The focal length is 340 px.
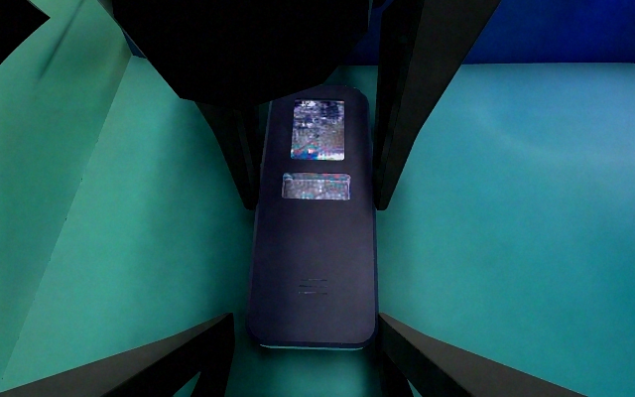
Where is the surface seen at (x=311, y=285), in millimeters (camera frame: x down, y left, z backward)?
(31, 2, -121)

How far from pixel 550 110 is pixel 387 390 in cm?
17.0

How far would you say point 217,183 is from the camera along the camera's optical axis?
0.16 metres

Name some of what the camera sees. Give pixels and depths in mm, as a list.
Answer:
- dark back cover (284, 228): 130 mm

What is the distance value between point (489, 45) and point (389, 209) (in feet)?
0.39

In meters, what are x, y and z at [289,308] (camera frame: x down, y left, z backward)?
(0.038, 0.010, -0.117)

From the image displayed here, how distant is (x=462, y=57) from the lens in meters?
0.09

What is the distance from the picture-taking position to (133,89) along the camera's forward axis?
190 millimetres

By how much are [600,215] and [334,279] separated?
12.8cm

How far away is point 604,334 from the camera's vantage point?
130 mm

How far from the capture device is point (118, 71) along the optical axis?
0.694 ft

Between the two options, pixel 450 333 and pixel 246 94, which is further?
pixel 450 333

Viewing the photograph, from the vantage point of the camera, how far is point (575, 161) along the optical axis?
0.552 ft

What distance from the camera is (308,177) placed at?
14.9cm

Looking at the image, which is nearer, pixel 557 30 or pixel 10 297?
pixel 10 297

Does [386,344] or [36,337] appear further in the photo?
[36,337]

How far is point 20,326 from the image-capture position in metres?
0.14

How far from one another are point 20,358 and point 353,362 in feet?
0.40
